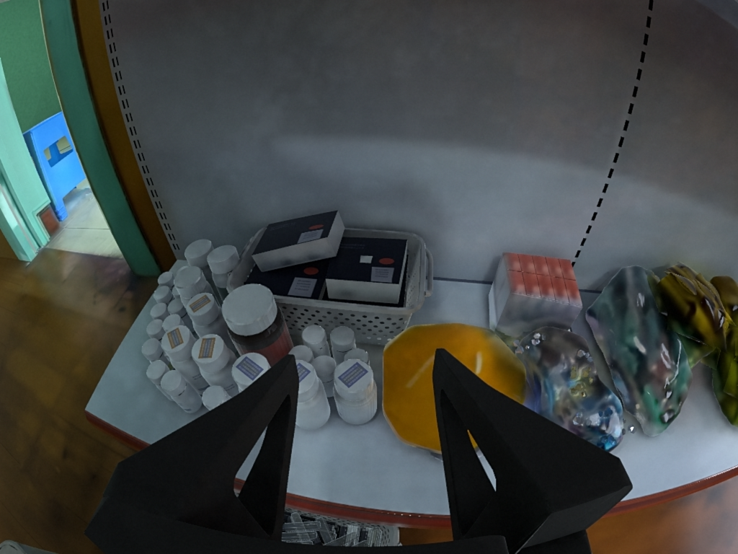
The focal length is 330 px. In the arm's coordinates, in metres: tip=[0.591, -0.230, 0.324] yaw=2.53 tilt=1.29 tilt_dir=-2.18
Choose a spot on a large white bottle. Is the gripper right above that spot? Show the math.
Large white bottle: at (352, 415)
Spot straight below the gripper: (372, 487)
Error right in the image ~ -0.020 m
Error up in the image ~ 0.074 m
Image right, in the arm's axes = (cos(yaw), sin(yaw)) = (cos(2.53), sin(2.53)) = (-0.819, 0.574)
Image up, in the arm's axes = (-sin(yaw), cos(yaw)) = (-0.574, -0.819)
Move = error right * image right + error up * image up = -0.020 * (-0.819, 0.574) + 0.074 * (-0.574, -0.819) = (-0.026, -0.072) m
New position = tip + move = (0.591, -0.230) + (-0.026, -0.072) = (0.565, -0.302) m
Distance to move = sqrt((-0.026)**2 + (-0.072)**2) = 0.077 m
Lined up (within 0.02 m)? 0.077 >= 0.02, so no
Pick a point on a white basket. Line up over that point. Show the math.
White basket: at (414, 244)
Spot straight below the gripper: (372, 487)
Error right in the image ~ 0.063 m
Error up in the image ~ 0.296 m
Image right, in the arm's axes = (cos(yaw), sin(yaw)) = (cos(2.53), sin(2.53)) = (-0.819, 0.574)
Image up, in the arm's axes = (-sin(yaw), cos(yaw)) = (-0.574, -0.819)
Move = error right * image right + error up * image up = 0.063 * (-0.819, 0.574) + 0.296 * (-0.574, -0.819) = (-0.222, -0.206) m
New position = tip + move = (0.591, -0.230) + (-0.222, -0.206) = (0.369, -0.436) m
Distance to move = sqrt((-0.222)**2 + (-0.206)**2) = 0.303 m
Already lined up (within 0.02 m)? 0.303 >= 0.02, so no
